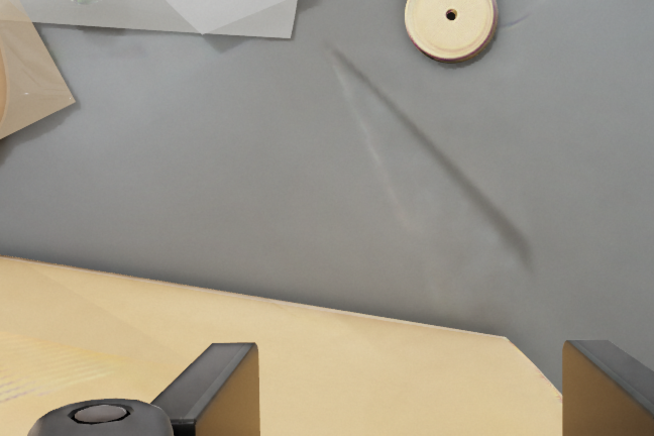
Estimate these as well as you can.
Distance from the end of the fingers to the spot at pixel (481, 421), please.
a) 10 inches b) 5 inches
b)

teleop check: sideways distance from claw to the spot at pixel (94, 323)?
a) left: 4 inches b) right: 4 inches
a)

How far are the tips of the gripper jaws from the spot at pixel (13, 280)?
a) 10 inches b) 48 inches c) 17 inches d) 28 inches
a)

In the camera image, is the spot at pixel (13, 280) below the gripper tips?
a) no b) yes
a)

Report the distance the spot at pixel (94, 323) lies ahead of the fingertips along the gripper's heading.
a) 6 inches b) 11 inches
a)

